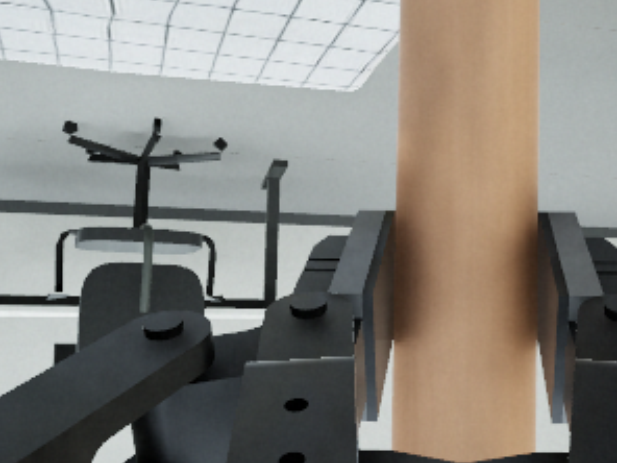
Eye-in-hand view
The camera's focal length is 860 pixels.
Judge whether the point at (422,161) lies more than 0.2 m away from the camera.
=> No
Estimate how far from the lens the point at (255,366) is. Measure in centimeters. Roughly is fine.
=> Approx. 10 cm
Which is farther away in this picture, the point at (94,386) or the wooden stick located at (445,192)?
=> The wooden stick located at (445,192)
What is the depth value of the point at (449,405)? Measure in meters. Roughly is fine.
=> Approx. 0.14 m
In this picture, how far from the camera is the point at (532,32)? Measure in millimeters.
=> Approx. 149 mm
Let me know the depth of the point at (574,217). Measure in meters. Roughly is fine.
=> Approx. 0.15 m
